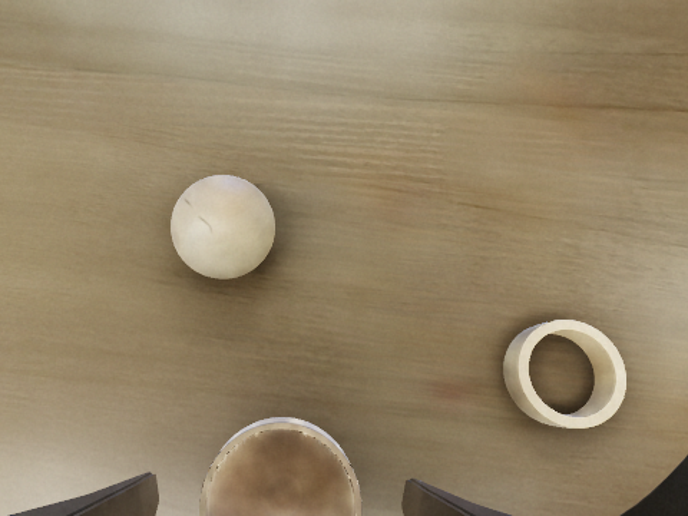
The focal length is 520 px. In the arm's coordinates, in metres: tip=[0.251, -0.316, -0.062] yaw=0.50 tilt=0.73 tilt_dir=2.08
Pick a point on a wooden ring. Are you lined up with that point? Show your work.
Wooden ring: at (515, 367)
Where the gripper would land if lowered straight down: (281, 477)
Offset right in the picture ~ 0.089 m
Offset up in the picture ~ 0.038 m
Picture right, in the arm's axes = (cos(yaw), sin(yaw)) = (cos(0.50), sin(0.50)) = (0.878, 0.479)
Picture up, in the arm's axes = (-sin(yaw), cos(yaw)) = (-0.479, 0.878)
Move = offset right * picture right + offset up * picture up = 0.089 * (0.878, 0.479) + 0.038 * (-0.479, 0.878) = (0.060, 0.076) m
Target = tip + move = (0.251, -0.316) + (0.060, 0.076) = (0.311, -0.240) m
Length of the move = sqrt(0.060**2 + 0.076**2) = 0.097 m
Lined up (within 0.02 m)? 0.097 >= 0.02, so no
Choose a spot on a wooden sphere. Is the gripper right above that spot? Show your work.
Wooden sphere: at (217, 227)
Where the gripper would land if lowered straight down: (281, 477)
Offset right in the picture ~ -0.025 m
Offset up in the picture ~ 0.084 m
Picture right, in the arm's axes = (cos(yaw), sin(yaw)) = (cos(0.50), sin(0.50)) = (0.878, 0.479)
Picture up, in the arm's axes = (-sin(yaw), cos(yaw)) = (-0.479, 0.878)
Move = offset right * picture right + offset up * picture up = -0.025 * (0.878, 0.479) + 0.084 * (-0.479, 0.878) = (-0.062, 0.062) m
Target = tip + move = (0.251, -0.316) + (-0.062, 0.062) = (0.189, -0.254) m
Length of the move = sqrt((-0.062)**2 + 0.062**2) = 0.088 m
Lined up (within 0.02 m)? 0.088 >= 0.02, so no
